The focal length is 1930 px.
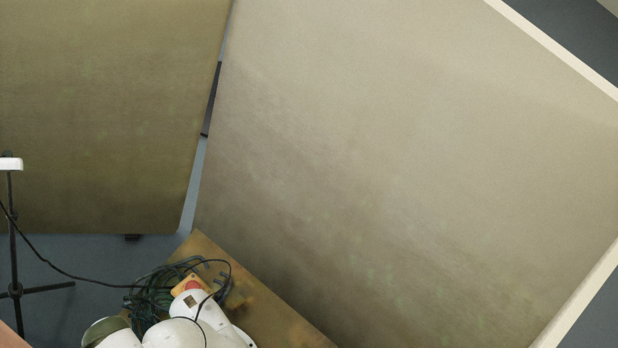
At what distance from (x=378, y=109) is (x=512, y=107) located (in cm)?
44.8

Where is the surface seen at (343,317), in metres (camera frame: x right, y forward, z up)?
(0.091, 5.039, -0.374)

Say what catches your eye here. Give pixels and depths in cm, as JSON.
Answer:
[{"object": "cream strip", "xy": [557, 329], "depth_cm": 318.3}]

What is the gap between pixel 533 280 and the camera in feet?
13.501

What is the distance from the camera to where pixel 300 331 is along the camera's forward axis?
4.684m

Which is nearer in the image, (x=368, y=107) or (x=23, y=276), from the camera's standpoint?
(x=368, y=107)

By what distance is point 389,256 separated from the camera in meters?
4.534

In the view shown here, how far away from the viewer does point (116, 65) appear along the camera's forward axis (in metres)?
4.310

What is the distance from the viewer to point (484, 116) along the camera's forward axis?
3715 millimetres

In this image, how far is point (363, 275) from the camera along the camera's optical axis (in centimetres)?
472.8

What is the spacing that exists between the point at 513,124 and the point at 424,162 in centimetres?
40.8

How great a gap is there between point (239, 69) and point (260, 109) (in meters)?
0.128

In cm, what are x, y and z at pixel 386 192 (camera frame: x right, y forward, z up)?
(17.2, 427.5, -4.1)

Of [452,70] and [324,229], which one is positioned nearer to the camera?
[452,70]

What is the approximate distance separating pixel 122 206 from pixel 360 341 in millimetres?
723

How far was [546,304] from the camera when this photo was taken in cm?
416.2

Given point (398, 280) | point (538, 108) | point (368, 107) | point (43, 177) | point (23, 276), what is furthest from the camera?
point (23, 276)

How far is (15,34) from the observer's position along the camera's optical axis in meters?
4.143
